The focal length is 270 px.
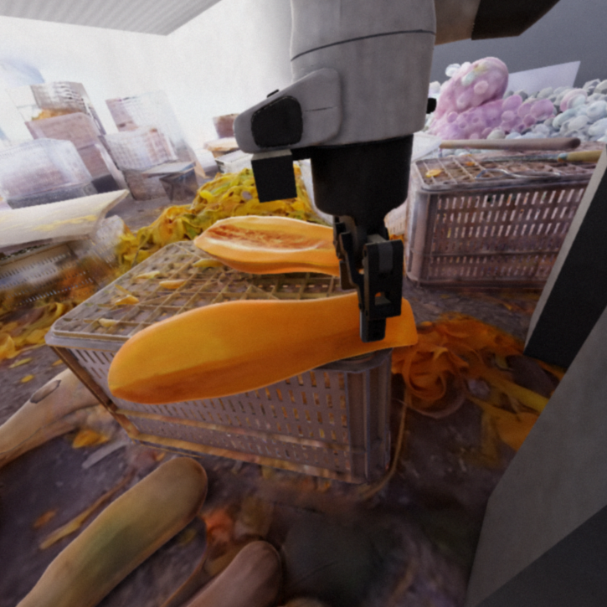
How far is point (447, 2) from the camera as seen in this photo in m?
0.18

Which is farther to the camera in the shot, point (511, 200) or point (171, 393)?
point (511, 200)

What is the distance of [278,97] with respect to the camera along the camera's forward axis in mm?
153

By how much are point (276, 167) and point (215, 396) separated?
21.2 cm

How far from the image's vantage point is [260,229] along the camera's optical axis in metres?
0.46

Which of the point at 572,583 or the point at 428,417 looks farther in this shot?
the point at 428,417

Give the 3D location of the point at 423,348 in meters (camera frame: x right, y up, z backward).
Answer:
(0.249, -0.095, -0.564)

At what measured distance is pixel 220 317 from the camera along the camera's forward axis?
0.834 feet

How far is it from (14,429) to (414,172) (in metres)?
1.14

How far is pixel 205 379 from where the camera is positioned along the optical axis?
0.839 ft

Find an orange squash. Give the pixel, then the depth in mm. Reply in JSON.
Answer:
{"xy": [321, 332], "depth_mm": 265}

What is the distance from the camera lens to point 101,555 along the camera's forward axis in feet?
1.14

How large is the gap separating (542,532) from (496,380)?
433 mm

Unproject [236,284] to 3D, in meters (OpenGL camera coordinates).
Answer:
(-0.109, 0.031, -0.435)

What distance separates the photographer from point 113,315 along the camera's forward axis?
0.42m

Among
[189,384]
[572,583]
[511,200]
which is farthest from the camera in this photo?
[511,200]

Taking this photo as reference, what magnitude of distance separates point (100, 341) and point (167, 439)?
249mm

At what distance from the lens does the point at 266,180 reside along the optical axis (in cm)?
16.7
